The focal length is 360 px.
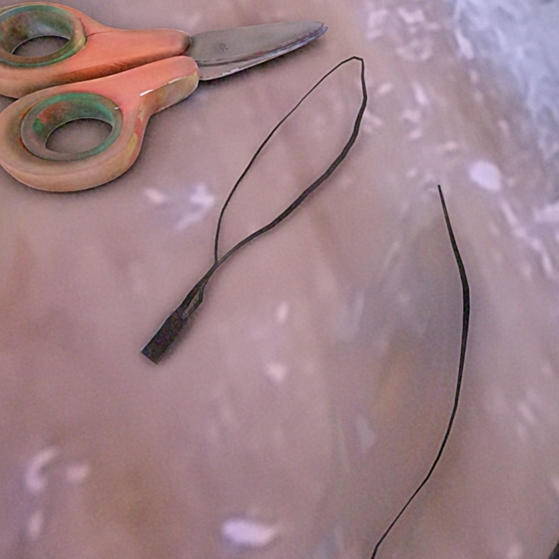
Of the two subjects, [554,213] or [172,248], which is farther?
[554,213]

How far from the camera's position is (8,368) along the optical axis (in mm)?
89

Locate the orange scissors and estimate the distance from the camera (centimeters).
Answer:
(89, 65), 10.8 centimeters

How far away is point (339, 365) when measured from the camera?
0.105 metres

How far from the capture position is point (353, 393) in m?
0.103

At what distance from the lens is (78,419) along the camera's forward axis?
0.089 m

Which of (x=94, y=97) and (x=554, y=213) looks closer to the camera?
(x=94, y=97)

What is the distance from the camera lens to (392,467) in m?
0.099

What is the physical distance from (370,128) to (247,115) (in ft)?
0.150

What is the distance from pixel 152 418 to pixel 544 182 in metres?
0.162

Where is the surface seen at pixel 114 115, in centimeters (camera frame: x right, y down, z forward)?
(-4.8, -4.8, 10.4)

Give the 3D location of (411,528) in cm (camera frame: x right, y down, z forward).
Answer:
(3.4, 6.5, 9.6)

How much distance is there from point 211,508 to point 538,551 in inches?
3.54

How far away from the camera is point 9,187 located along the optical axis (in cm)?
10.2

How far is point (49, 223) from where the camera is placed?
10.1 cm

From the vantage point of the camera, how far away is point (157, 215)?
0.352 ft

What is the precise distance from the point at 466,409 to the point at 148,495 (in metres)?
0.090

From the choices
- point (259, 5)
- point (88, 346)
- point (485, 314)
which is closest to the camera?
point (88, 346)
